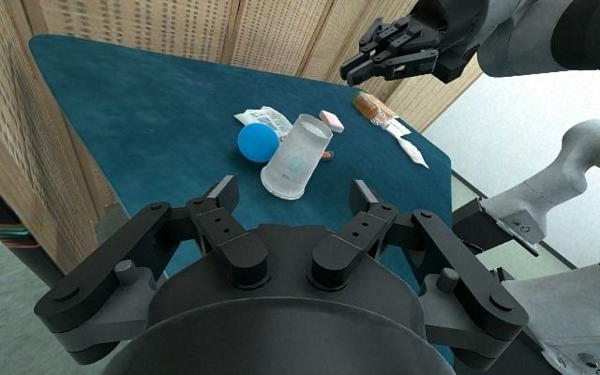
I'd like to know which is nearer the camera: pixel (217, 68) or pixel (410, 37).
Pixel (410, 37).
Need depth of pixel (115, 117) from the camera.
~25.1 centimeters.
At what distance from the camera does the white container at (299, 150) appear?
~24.7 centimeters.
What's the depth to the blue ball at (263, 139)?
~27.6 centimeters.
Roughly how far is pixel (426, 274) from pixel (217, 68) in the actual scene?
~58.1 centimeters.
